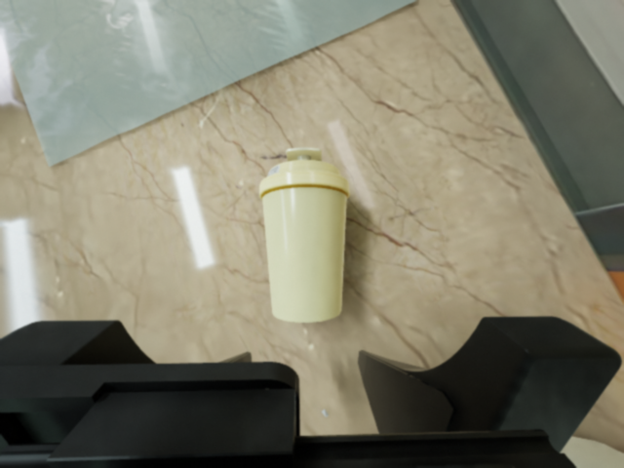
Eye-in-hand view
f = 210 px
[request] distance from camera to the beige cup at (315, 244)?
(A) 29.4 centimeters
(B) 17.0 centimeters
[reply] B
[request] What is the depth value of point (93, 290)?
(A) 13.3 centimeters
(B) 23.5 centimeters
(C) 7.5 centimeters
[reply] B
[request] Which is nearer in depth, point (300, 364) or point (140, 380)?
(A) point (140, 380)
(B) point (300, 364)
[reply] A
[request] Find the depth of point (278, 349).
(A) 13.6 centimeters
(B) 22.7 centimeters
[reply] B
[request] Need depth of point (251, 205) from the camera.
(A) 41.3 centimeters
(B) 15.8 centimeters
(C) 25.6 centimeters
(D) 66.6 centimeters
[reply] C
